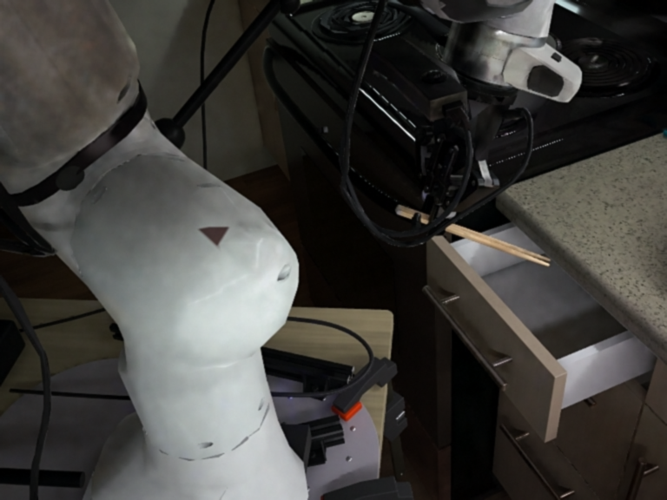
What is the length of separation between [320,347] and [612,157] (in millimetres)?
548

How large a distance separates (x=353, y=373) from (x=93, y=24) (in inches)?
23.54

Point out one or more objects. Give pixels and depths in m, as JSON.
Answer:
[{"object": "wooden chopstick", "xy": [461, 228], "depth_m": 0.797}]

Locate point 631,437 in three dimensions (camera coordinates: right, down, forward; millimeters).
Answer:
(416, 261, 993)

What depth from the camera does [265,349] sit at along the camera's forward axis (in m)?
0.87

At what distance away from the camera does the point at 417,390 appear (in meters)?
1.40

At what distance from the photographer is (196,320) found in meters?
0.39

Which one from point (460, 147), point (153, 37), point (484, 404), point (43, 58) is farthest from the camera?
point (153, 37)

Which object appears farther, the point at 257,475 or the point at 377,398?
the point at 377,398

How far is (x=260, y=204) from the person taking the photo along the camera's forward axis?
2.59m

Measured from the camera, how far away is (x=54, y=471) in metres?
0.71

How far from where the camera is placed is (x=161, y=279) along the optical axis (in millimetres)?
395

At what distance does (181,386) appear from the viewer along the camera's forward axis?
1.644 ft

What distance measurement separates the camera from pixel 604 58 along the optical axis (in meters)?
1.22

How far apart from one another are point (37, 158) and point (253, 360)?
23.6cm

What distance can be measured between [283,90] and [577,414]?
805 mm

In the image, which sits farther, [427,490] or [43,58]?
[427,490]

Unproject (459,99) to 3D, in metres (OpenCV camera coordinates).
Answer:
(0.106, -0.127, 0.599)
